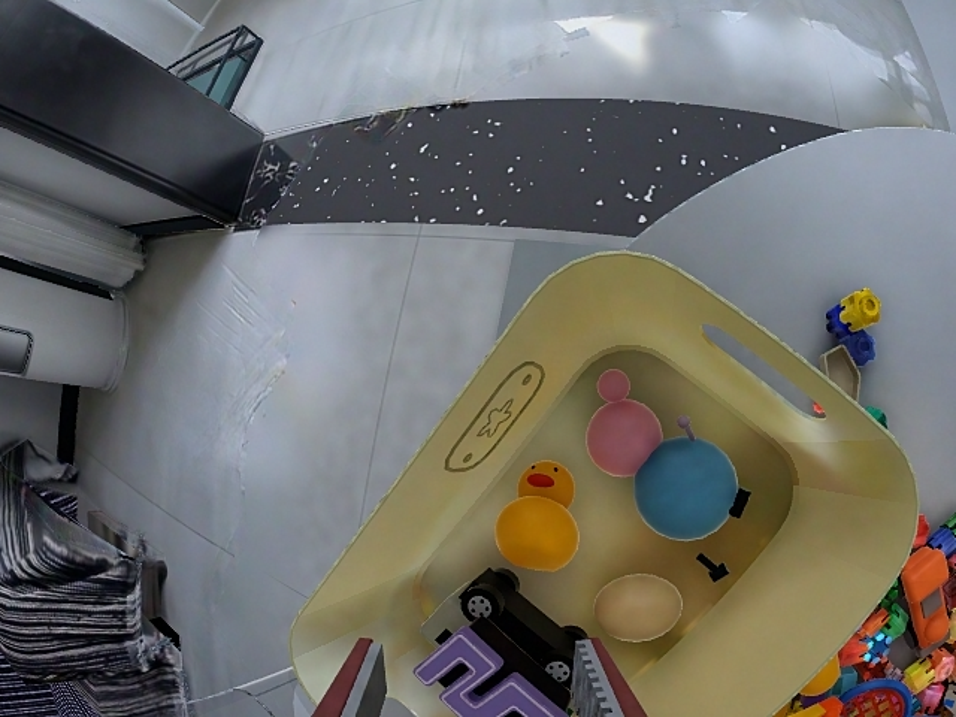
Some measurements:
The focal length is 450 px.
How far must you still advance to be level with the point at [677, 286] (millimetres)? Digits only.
30

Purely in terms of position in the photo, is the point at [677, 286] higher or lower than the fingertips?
higher

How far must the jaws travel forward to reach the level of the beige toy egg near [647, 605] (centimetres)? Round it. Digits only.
8

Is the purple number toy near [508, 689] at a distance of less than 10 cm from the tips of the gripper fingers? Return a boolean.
true

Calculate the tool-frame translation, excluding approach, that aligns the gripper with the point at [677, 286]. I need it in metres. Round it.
right 0.07 / up 0.11

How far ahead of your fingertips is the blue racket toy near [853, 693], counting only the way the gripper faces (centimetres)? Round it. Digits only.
4

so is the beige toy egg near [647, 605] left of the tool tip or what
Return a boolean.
false

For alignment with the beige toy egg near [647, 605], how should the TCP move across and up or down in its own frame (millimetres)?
right 78 / down 25

